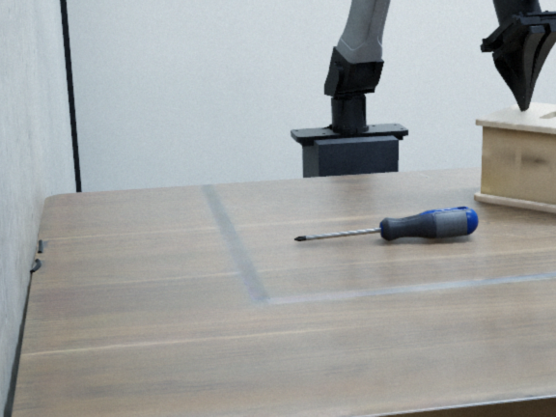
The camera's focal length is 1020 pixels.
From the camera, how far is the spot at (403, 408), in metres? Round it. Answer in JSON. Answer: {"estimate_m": 0.8}
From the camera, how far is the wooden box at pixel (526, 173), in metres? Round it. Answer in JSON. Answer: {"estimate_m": 1.3}
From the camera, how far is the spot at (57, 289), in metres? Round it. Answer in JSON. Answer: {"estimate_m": 1.1}
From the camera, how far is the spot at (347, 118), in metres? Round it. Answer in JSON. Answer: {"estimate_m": 1.8}
